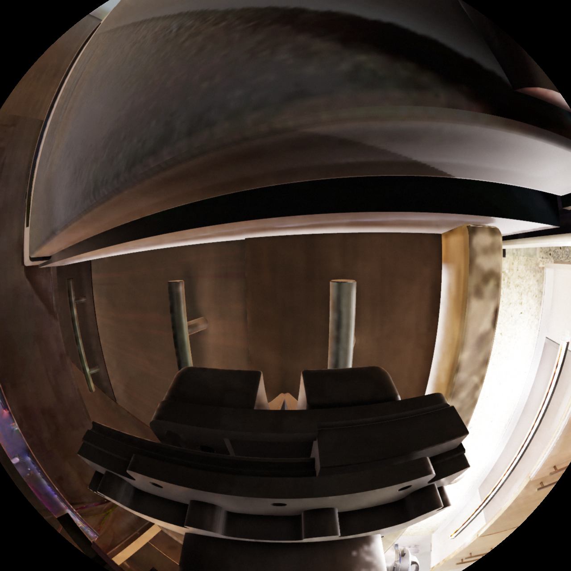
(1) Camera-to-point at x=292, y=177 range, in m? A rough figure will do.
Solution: About 0.08 meters
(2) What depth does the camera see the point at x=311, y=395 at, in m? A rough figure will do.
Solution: About 0.04 meters
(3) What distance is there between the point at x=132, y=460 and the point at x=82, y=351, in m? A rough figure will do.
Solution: About 0.41 meters
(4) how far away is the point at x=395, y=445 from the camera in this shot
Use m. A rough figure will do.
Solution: About 0.03 meters
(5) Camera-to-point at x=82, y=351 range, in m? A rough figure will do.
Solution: About 0.27 meters
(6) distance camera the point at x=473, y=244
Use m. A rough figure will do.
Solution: About 0.08 meters
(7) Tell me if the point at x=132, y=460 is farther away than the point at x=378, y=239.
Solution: No
